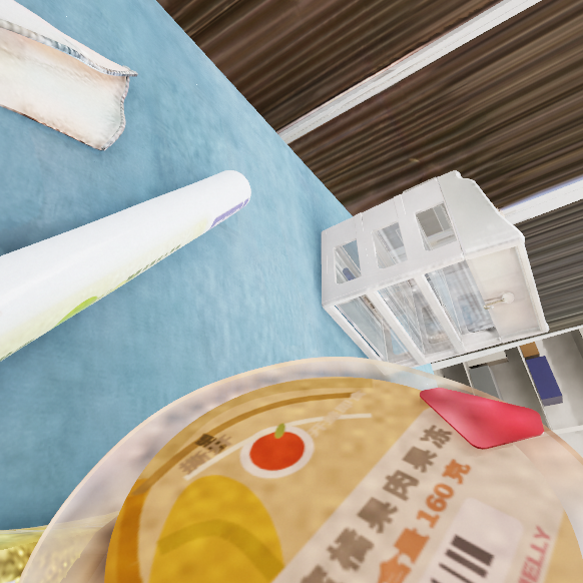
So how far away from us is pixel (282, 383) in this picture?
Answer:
0.106 meters
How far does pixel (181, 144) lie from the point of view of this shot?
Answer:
0.370 meters
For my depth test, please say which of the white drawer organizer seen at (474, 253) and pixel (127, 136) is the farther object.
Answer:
the white drawer organizer seen at (474, 253)
